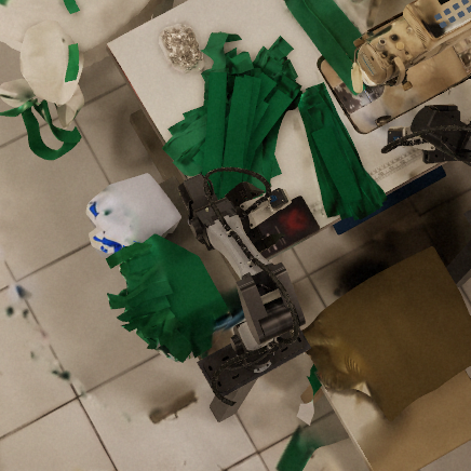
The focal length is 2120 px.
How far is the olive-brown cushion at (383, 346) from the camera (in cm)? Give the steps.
Actual size ≈ 35.5 cm
Edge pixels: (325, 386), (461, 295)
Size in pixels = sqrt((461 - 325)^2 + (386 - 295)^2) = 164 px
Distance from the camera = focal length * actual size / size in pixels = 2120 * 35.5 / 164 = 458.9 cm
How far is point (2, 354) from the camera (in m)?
4.892
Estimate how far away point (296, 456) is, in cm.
485.5
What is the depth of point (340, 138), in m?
4.277
